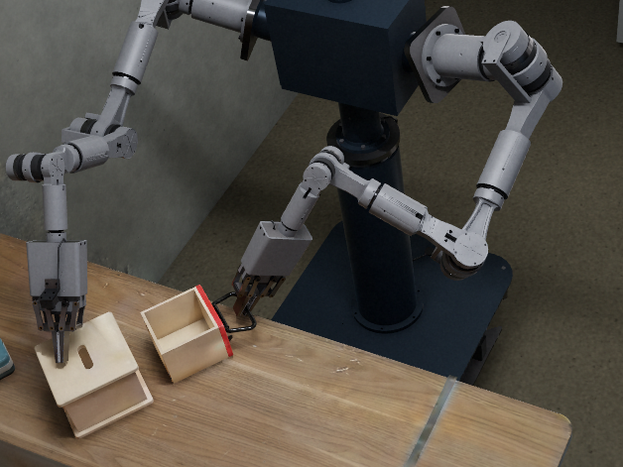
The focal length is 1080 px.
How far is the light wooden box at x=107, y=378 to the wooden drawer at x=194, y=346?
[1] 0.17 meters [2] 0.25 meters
[1] 0.17 meters
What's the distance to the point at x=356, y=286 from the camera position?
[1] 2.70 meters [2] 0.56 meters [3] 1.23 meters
[1] 2.70 meters
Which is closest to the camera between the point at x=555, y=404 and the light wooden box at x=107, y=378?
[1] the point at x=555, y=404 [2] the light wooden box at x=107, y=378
[2] the light wooden box at x=107, y=378
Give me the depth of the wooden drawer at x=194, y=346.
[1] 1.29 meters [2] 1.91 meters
[2] 1.91 meters
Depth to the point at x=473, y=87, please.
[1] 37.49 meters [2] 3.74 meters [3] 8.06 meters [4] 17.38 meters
[2] 3.74 meters
